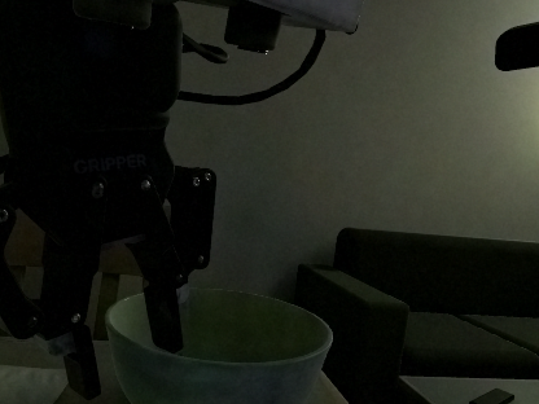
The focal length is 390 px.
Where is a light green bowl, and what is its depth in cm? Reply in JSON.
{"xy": [255, 356], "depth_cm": 32.1}
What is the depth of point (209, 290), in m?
0.338
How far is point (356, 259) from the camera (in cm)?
176.6
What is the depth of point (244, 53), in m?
1.774
